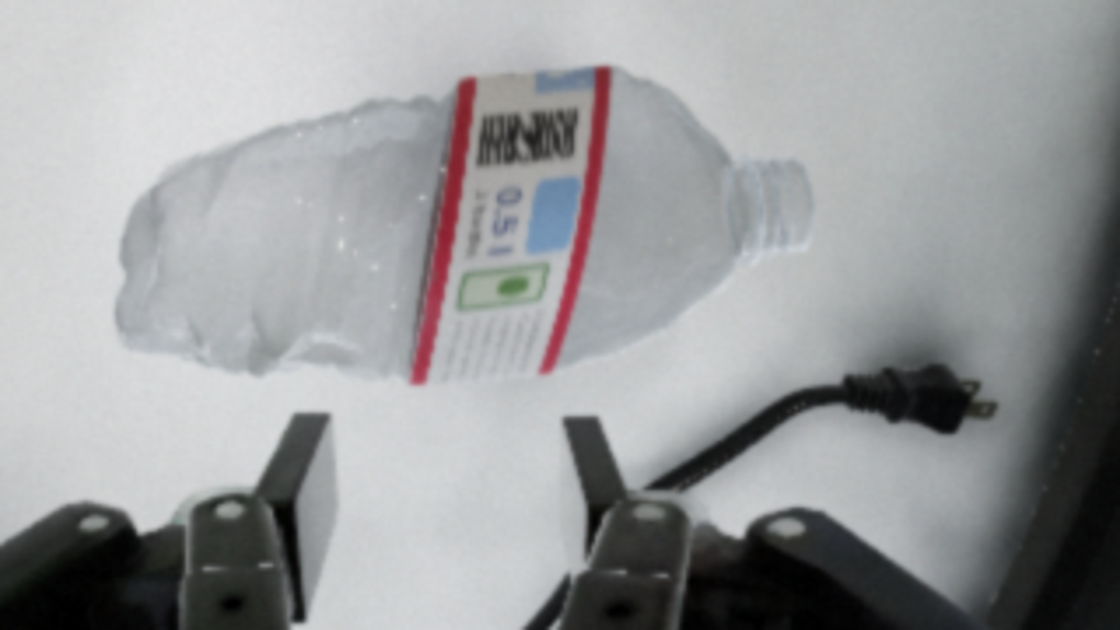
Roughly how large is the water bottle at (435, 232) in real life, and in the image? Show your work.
Actual size ≈ 16.8 cm
Endpoints: (122, 263), (811, 195)
Size in the image = sqrt((811 - 122)^2 + (263 - 195)^2) = 692 px
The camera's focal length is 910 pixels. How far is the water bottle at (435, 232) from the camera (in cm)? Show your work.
Distance = focal length * actual size / size in the image = 910 * 16.8 / 692 = 22.1 cm
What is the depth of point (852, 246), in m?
0.27
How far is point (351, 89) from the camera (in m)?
0.25
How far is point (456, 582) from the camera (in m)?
0.29
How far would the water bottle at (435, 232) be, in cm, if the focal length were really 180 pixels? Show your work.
Distance = focal length * actual size / size in the image = 180 * 16.8 / 692 = 4.4 cm
